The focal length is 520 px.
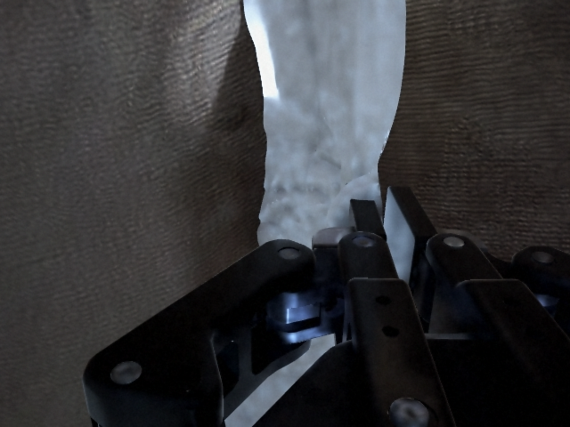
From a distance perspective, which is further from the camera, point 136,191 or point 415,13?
point 415,13

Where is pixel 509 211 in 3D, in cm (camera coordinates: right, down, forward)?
(15.0, -0.2, 35.1)

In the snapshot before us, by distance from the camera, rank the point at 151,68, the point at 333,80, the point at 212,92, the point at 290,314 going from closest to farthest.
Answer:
the point at 290,314 → the point at 333,80 → the point at 151,68 → the point at 212,92

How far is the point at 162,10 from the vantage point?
0.300m

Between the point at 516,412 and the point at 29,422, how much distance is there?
0.979 ft

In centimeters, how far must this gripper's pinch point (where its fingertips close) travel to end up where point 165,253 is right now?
18.4

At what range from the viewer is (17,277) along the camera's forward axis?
27.6cm

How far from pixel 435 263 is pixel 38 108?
0.746 ft

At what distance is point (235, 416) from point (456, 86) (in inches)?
9.90

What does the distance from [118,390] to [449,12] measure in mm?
318

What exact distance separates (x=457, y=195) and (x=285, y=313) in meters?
0.277

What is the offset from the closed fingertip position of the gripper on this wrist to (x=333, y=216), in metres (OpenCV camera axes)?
(-0.014, 0.001, -0.012)

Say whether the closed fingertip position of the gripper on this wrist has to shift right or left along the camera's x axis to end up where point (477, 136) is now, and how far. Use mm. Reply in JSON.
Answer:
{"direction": "right", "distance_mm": 98}

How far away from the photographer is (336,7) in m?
0.210

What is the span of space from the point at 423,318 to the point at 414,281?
0.011 m

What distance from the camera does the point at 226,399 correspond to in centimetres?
10.6

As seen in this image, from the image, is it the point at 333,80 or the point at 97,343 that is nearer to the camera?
the point at 333,80

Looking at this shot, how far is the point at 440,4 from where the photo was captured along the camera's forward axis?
328 millimetres

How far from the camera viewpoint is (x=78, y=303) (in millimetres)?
295

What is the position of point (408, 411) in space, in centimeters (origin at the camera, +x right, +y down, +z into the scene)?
(1.7, 2.7, 7.2)

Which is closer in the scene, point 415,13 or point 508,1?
point 508,1

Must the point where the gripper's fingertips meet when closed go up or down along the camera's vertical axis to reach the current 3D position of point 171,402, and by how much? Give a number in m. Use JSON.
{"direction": "down", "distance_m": 0.029}

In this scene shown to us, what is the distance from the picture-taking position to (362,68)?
0.570ft

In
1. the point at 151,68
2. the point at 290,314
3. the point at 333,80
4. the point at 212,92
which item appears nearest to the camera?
the point at 290,314

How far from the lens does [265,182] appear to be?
0.337m

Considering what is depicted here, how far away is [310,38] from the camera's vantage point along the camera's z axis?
268 mm

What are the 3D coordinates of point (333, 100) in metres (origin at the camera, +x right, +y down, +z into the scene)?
(0.024, -0.055, 0.254)
